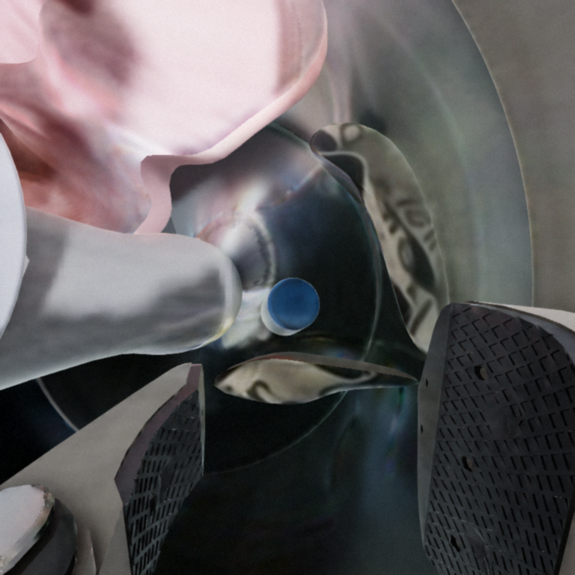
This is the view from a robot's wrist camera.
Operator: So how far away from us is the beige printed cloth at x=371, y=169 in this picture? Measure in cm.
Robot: about 14.7 cm
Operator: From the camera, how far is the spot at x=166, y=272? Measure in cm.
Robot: about 14.7 cm
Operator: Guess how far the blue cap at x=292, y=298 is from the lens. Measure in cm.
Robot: about 18.7 cm
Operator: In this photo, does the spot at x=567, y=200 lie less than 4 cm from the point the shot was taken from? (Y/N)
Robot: N
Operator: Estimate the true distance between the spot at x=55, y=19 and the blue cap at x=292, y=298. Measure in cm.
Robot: about 16.0 cm
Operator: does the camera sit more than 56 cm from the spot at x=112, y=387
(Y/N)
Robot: N
